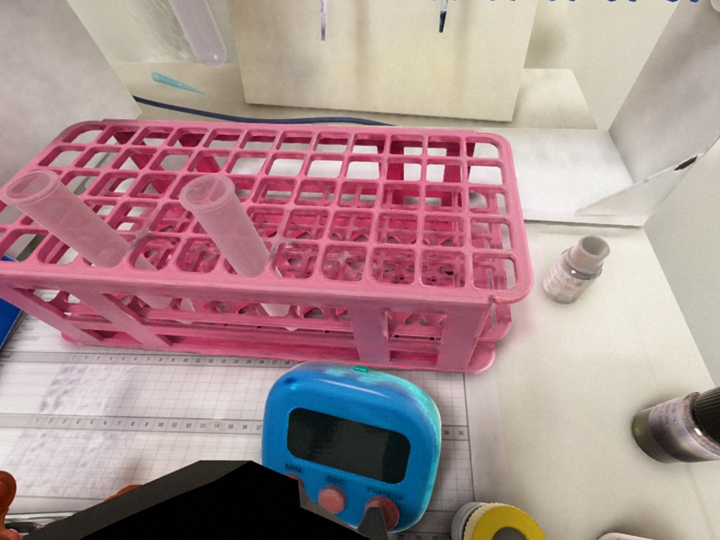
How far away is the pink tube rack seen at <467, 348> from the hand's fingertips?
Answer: 7.6 cm
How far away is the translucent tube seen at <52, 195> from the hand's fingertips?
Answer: 15.4 cm
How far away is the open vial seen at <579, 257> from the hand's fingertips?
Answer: 15.1 cm
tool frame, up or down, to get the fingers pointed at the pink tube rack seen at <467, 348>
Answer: up
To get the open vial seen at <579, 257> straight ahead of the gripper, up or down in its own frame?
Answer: up
